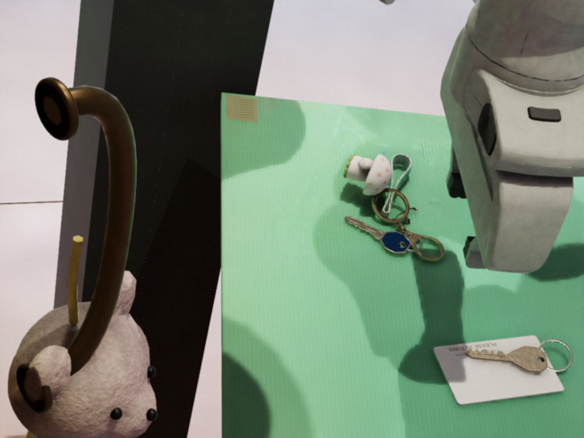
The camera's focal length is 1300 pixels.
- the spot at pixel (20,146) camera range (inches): 79.1
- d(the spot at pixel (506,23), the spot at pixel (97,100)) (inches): 19.0
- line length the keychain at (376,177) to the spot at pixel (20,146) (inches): 42.8
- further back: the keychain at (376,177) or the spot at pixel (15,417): spot at pixel (15,417)
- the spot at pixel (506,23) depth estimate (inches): 31.4
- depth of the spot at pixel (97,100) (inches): 14.3
